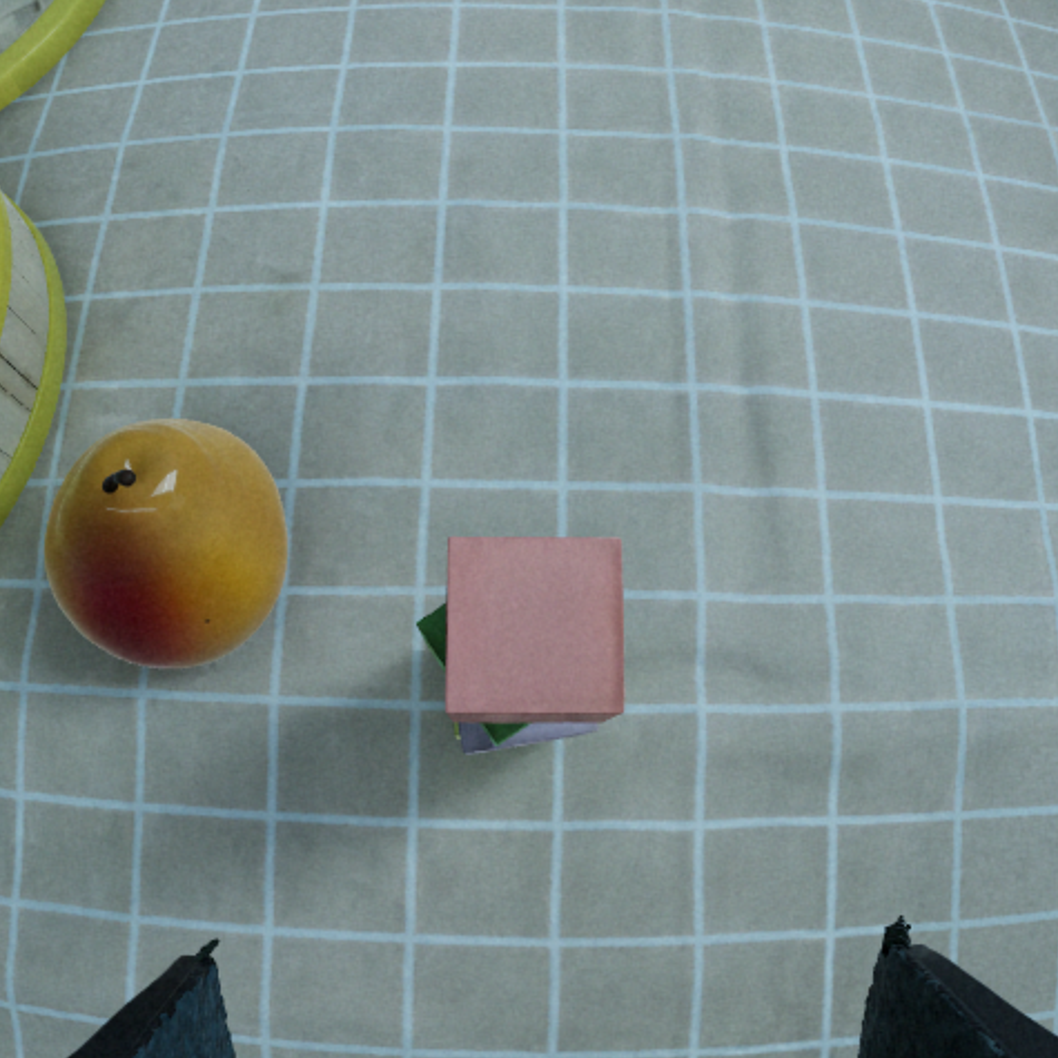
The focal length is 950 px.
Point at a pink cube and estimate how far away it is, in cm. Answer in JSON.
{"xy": [557, 631], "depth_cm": 17.9}
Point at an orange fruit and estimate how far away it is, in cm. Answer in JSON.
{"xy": [170, 533], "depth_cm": 24.5}
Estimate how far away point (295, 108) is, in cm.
36.5
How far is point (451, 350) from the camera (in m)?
0.340
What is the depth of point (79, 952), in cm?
29.0
